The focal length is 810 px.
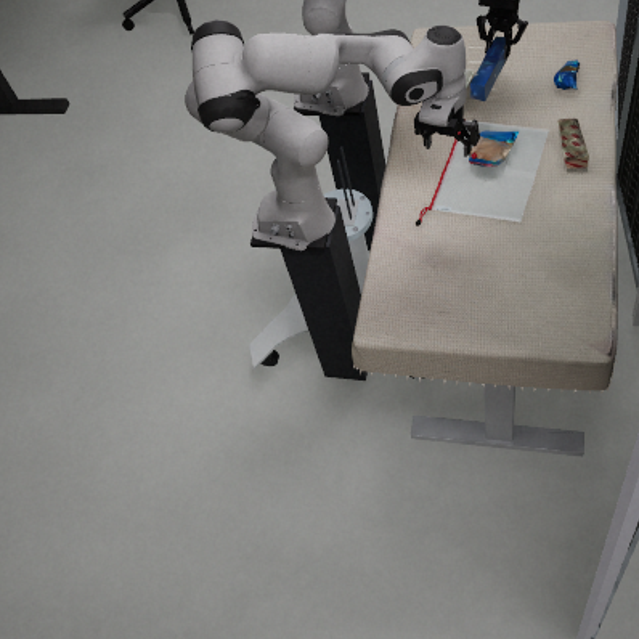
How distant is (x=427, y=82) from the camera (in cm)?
164.0

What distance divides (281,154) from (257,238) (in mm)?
356

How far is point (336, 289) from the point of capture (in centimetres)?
225.9

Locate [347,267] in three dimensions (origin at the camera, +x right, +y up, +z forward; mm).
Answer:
(80, 149, 2307)

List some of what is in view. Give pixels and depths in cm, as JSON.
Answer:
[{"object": "blue cookie box", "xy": [488, 73], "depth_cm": 212.8}, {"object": "translucent zip bag", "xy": [517, 179], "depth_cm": 210.0}, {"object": "rounded rectangular box", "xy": [582, 158], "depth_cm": 205.2}]

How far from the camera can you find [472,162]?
2.116 metres

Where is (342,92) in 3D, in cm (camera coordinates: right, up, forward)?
(6.7, 65.1, 230.6)

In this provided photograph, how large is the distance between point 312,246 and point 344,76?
0.543m

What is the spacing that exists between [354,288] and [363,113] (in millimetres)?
513

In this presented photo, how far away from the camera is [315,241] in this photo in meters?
2.096

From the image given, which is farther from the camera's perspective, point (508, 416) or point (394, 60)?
point (508, 416)

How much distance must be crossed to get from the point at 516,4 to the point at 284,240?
2.740 ft

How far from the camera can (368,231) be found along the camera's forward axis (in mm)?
2822

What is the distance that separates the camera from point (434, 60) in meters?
1.627

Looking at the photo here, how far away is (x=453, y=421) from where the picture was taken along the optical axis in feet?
8.255

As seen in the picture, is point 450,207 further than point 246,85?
Yes

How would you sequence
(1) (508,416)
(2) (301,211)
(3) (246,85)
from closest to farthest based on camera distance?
(3) (246,85) → (2) (301,211) → (1) (508,416)

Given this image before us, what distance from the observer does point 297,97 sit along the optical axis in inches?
95.11
